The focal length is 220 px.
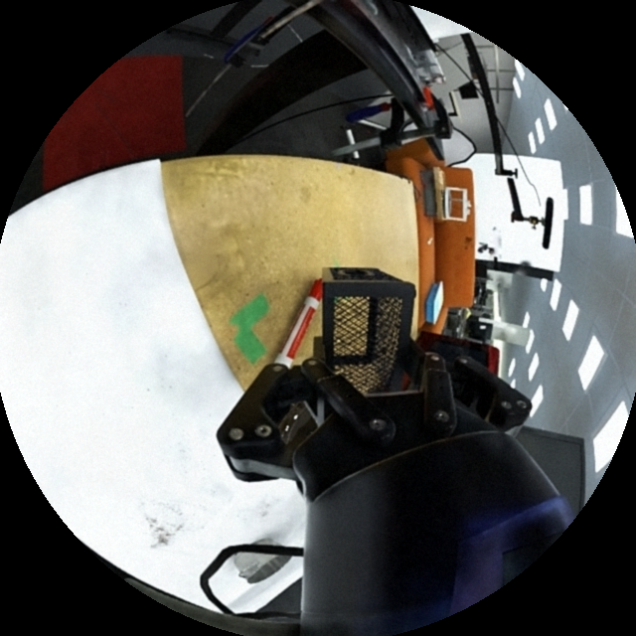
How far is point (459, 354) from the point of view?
518 millimetres

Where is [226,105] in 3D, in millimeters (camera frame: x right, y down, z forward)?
(-195, -449, 295)

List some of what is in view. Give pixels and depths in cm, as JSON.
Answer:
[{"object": "red white marker", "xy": [310, 306], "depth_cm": 26.1}, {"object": "black mesh box", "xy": [397, 288], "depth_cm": 13.5}]

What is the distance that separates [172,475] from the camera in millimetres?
163

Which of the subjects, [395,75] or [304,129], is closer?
[395,75]

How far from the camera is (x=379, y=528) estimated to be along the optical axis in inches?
1.05

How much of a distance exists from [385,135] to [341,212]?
0.196 m

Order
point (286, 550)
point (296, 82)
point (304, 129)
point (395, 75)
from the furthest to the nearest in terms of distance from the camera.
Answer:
point (304, 129), point (296, 82), point (395, 75), point (286, 550)

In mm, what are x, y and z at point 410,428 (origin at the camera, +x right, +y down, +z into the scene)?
(35, 42, 73)

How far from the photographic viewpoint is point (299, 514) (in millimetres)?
373

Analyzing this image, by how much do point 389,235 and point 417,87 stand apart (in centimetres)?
29.5

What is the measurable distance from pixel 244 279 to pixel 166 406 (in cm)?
14.3

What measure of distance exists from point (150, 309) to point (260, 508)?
1.163 feet

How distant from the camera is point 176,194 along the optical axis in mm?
138

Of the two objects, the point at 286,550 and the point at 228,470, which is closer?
the point at 286,550

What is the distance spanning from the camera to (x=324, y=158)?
1.200 metres

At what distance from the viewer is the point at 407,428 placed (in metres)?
0.073

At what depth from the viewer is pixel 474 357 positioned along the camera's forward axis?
492mm
